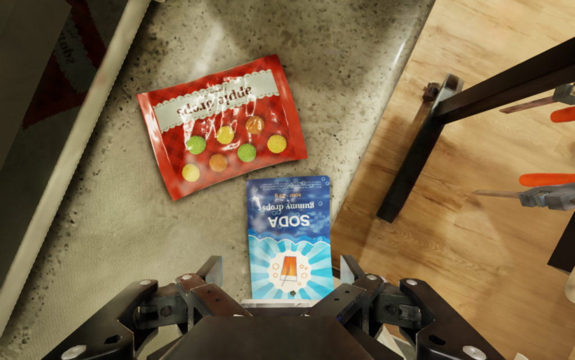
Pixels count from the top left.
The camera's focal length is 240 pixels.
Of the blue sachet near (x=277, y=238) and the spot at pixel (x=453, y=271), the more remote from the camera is the spot at pixel (x=453, y=271).
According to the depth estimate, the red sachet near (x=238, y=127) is twenty-one centimetres from the camera.
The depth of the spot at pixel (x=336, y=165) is twenty-four centimetres.
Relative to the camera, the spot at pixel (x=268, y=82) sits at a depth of twenty-two centimetres.
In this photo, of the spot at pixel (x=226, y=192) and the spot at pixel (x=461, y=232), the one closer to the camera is the spot at pixel (x=226, y=192).
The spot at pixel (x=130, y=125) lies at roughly twenty-three centimetres from the camera.
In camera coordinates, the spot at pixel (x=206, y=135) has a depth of twenty-two centimetres.
